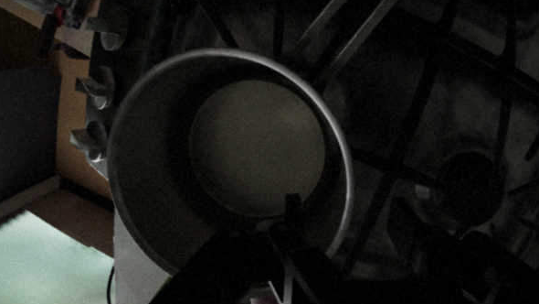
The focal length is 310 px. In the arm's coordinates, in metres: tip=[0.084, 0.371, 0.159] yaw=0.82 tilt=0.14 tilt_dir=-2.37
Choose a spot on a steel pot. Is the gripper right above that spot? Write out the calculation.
Steel pot: at (190, 118)
Going straight down, the gripper lands at: (341, 163)
Offset right in the picture ≈ -0.140 m
Offset up in the picture ≈ 0.030 m
Picture right, in the arm's axes = (cos(yaw), sin(yaw)) = (cos(0.82), sin(0.82)) = (0.682, 0.731)
Picture up, in the arm's axes = (-sin(yaw), cos(yaw)) = (-0.731, 0.682)
Move = offset right × picture right + offset up × picture up = -0.140 × (0.682, 0.731) + 0.030 × (-0.731, 0.682) = (-0.117, -0.082) m
New position = tip + move = (0.084, 0.371) + (-0.117, -0.082) = (-0.033, 0.289) m
Distance to move = √((-0.117)² + (-0.082)²) = 0.143 m
Lined up (within 0.02 m)? 0.143 ≥ 0.02, so no
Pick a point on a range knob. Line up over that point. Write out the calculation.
Range knob: at (111, 38)
Going straight down, the gripper lands at: (341, 163)
Offset right in the picture ≈ -0.248 m
Offset up in the picture ≈ 0.118 m
Picture right, in the arm's axes = (cos(yaw), sin(yaw)) = (cos(0.82), sin(0.82)) = (0.682, 0.731)
Picture up, in the arm's axes = (-sin(yaw), cos(yaw)) = (-0.731, 0.682)
Move = offset right × picture right + offset up × picture up = -0.248 × (0.682, 0.731) + 0.118 × (-0.731, 0.682) = (-0.255, -0.101) m
New position = tip + move = (0.084, 0.371) + (-0.255, -0.101) = (-0.171, 0.270) m
Distance to move = √((-0.255)² + (-0.101)²) = 0.274 m
Lined up before the move (within 0.02 m)? 0.274 ≥ 0.02, so no
